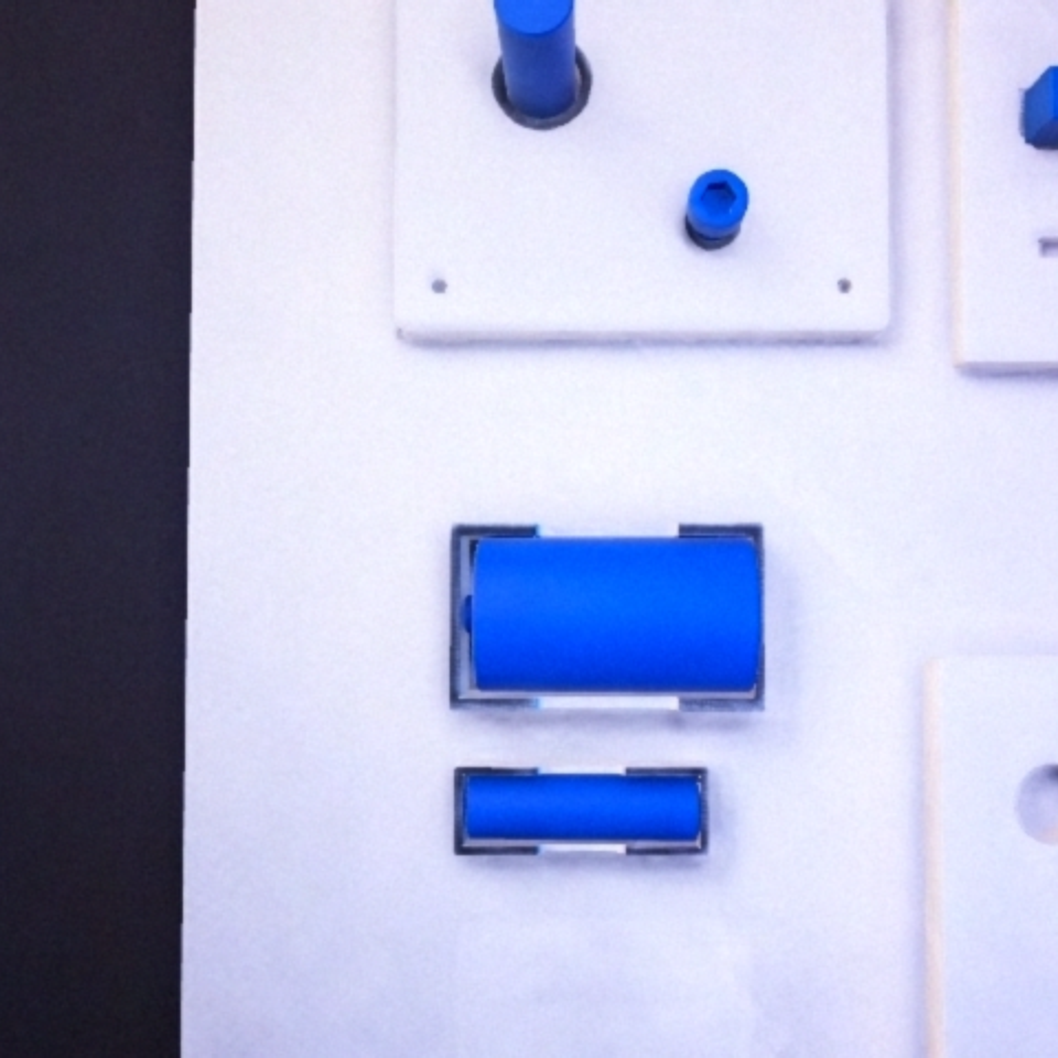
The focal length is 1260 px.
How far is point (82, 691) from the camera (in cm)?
29.3
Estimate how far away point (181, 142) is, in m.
0.298
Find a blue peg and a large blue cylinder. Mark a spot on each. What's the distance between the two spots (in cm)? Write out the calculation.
Blue peg: at (552, 89), depth ≈ 26.9 cm
Large blue cylinder: at (574, 618), depth ≈ 25.3 cm
Offset across the image ≈ 11.2 cm
Depth offset = 26.9 − 25.3 = 1.6 cm
Distance = √(offset across the image² + depth offset²) = √(11.2² + 1.6²) = 11.3 cm
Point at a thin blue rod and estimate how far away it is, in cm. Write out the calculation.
Position in the image: (611, 805)
Edges: (465, 805), (698, 808)
Span in the image = √((698 − 465)² + (808 − 805)²) = 233 px
True span ≈ 5.0 cm
Depth = focal length × true span ÷ span in the image = 1260 × 5.0 ÷ 233 = 27.0 cm
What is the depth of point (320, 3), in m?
0.293
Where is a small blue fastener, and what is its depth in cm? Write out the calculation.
Position in the image: (717, 199)
Edges: (717, 170), (717, 240)
Span in the image = 240 − 170 = 70 px
True span ≈ 1.4 cm
Depth = focal length × true span ÷ span in the image = 1260 × 1.4 ÷ 70 = 25.2 cm
